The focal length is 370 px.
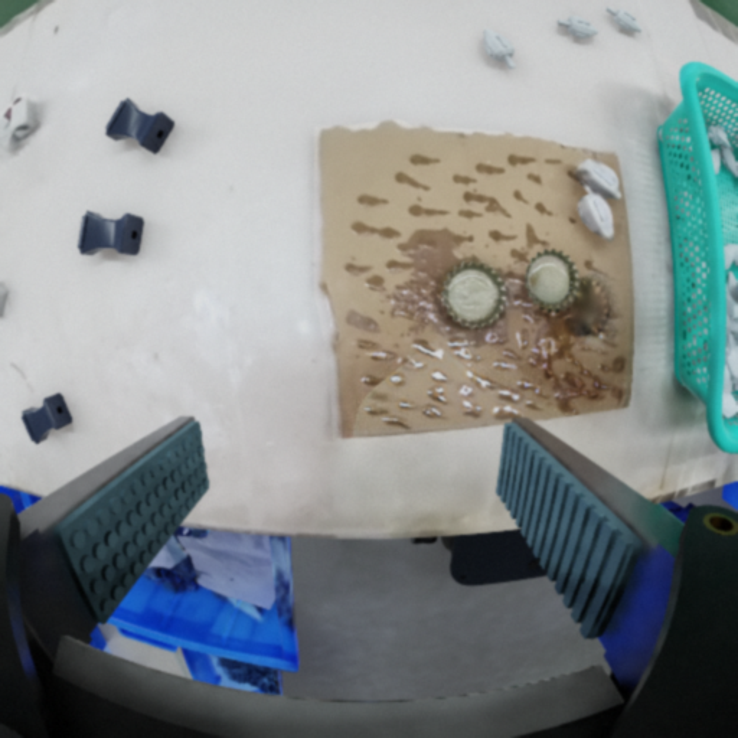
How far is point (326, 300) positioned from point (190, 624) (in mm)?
505

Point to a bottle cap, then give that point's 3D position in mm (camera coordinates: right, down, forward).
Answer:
[470,287], at (47, -38, 166)

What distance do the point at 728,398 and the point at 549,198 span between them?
160mm

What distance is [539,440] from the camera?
8.2 centimetres

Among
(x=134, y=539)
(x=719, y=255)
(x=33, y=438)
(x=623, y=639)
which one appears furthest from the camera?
(x=33, y=438)

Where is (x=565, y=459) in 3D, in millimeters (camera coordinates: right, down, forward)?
(42, 19, 70)

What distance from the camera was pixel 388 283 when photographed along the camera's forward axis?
0.557 ft

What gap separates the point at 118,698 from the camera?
1.9 centimetres

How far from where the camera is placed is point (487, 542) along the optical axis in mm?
745

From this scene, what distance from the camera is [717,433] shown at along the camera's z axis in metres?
0.131

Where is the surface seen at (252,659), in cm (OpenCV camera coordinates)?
(-15.0, 37.5, 36.6)

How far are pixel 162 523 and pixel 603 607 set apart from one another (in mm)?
92

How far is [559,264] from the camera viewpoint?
163 millimetres

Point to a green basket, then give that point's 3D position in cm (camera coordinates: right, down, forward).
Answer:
(707, 209), at (16.1, -7.6, 11.5)

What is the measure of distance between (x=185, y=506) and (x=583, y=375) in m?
0.191

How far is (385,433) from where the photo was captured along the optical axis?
0.184m

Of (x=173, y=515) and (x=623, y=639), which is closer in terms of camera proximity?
(x=623, y=639)

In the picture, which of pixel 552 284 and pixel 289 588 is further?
pixel 289 588

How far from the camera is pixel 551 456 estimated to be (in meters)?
0.075
